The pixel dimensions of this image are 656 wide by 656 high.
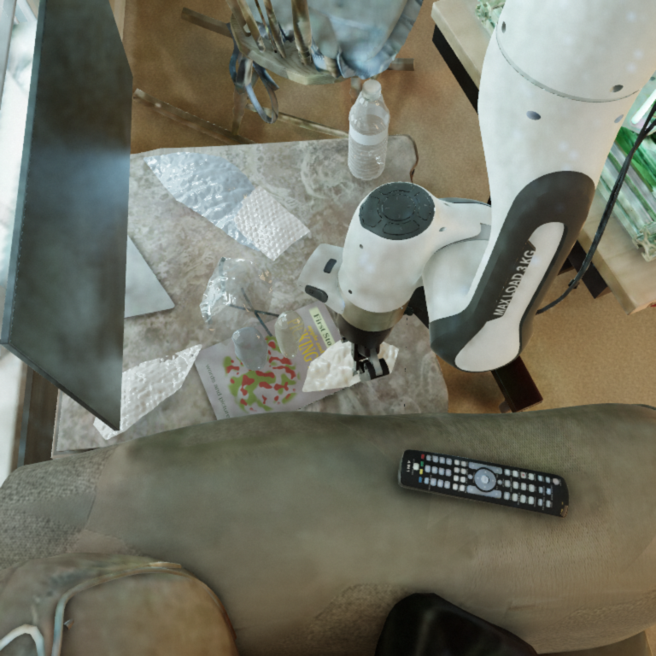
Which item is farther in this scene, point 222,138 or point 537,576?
point 222,138

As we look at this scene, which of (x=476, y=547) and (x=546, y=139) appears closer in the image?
(x=546, y=139)

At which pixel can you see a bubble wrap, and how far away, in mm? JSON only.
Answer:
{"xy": [149, 377], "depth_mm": 934}

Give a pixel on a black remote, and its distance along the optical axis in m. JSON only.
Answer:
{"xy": [501, 490], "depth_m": 0.709}

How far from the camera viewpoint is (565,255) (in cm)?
48.2

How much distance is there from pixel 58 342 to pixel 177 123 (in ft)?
4.62

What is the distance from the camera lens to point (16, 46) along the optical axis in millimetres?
1250

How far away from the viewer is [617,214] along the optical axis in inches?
33.37

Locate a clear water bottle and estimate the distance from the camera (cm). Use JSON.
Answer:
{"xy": [375, 129], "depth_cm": 93.8}

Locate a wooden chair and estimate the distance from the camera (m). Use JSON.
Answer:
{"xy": [277, 55], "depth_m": 1.382}

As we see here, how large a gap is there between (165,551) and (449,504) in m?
0.34

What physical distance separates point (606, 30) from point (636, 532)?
0.60m

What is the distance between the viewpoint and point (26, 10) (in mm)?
1248

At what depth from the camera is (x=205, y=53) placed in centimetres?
193.3

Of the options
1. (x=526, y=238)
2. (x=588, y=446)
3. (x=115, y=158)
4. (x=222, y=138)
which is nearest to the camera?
(x=526, y=238)

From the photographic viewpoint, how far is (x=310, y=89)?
1.87 metres

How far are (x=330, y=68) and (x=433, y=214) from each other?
2.921ft

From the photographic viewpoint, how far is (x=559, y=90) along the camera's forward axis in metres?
0.39

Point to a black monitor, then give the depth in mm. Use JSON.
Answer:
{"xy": [89, 112], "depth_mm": 750}

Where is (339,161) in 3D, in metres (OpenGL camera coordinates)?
(0.021, 0.300, -1.086)

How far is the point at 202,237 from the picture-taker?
3.403 feet

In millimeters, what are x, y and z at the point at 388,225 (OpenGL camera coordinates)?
(56, 95, -562)
